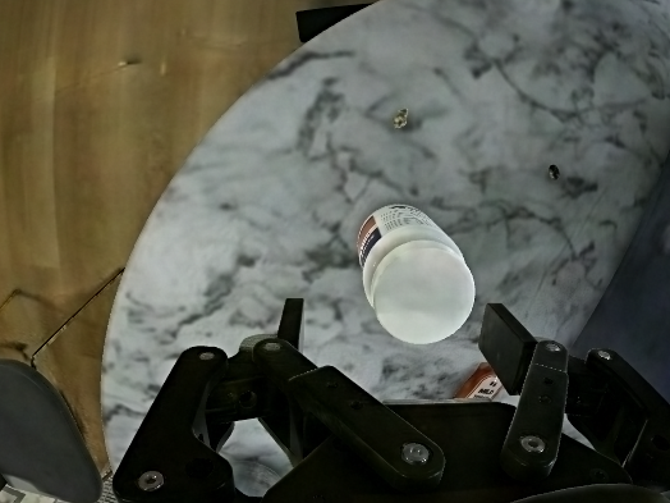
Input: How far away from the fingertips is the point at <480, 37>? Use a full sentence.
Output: Distance from the claw tips to the point at <480, 37> is estimated at 188 mm.
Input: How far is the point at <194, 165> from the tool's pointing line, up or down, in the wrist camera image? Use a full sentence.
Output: In the gripper's frame, the point at <194, 165> sits relative to its pointing line, up or down, at 55 mm up.
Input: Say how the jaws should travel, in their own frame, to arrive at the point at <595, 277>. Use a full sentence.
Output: Measured from the fingertips in the gripper's frame, the point at <595, 277> lies 180 mm right, 13 mm down and 95 mm forward.
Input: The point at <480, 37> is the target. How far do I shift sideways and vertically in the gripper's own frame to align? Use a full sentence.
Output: To line the gripper up with the point at <480, 37> in its own frame, it should move 69 mm right and 144 mm up.
